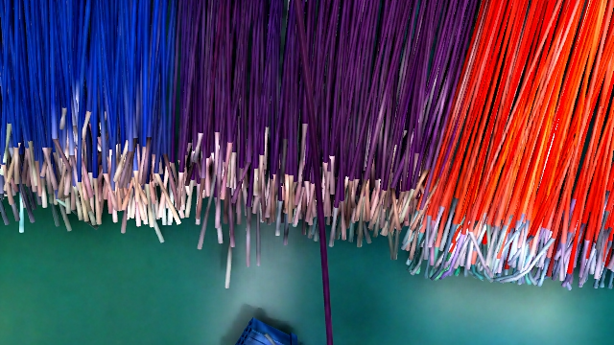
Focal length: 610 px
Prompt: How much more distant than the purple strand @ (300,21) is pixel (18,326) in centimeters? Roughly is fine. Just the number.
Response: 12

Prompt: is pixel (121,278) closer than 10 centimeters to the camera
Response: no

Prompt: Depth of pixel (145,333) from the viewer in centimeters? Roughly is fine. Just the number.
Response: 20

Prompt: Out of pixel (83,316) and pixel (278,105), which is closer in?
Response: pixel (278,105)

